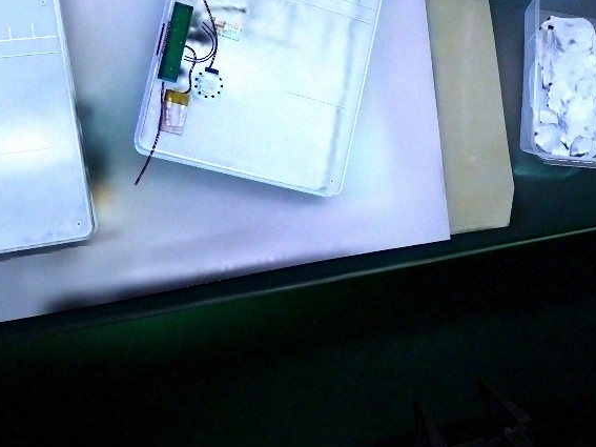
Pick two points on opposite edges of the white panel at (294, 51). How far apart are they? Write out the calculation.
Real size ≈ 18.7 cm
Edge pixels: (165, 24), (367, 67)
Apparent size = √((367 − 165)² + (67 − 24)²) = 207 px
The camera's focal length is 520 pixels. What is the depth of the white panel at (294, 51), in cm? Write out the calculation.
Distance from the camera = focal length × real size ÷ apparent size = 520 × 18.7 ÷ 207 = 47.0 cm
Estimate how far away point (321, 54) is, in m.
0.48
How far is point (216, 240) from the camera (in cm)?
49.8
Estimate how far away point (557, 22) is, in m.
0.55
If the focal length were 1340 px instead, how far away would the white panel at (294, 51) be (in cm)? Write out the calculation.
Distance from the camera = focal length × real size ÷ apparent size = 1340 × 18.7 ÷ 207 = 121.1 cm
